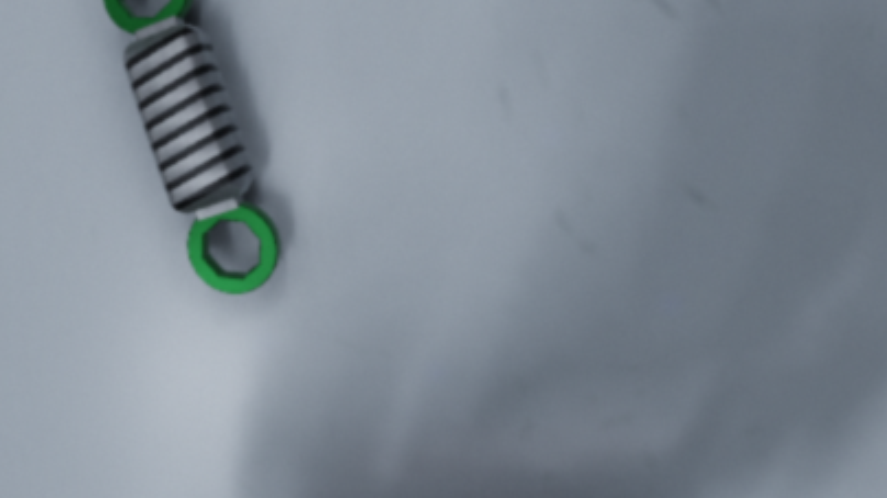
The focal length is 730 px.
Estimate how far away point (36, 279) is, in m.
0.144
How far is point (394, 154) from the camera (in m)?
0.141
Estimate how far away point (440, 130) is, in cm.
14.0
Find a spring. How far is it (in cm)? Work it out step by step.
Pixel: (187, 159)
Endpoints: (145, 133), (230, 105)
Span in pixels = √((230 − 145)² + (133 − 105)²) = 89 px
Real span ≈ 1.7 cm
Distance from the camera = focal length × real span ÷ span in pixels = 730 × 1.7 ÷ 89 = 13.9 cm
